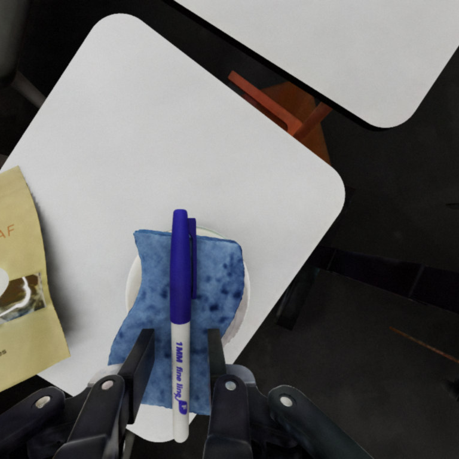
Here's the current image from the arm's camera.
| gripper aim correction toward point 246,159 (cm; count right and down as positive) | 6.5, -14.8 |
| gripper aim correction toward point 290,14 (cm; use signs: + is right and down) | 11.4, -31.2 |
| axial distance tip to point 290,14 (cm) | 11.4 |
| point 246,159 forward distance from tips along the tool axis (cm) | 11.4 |
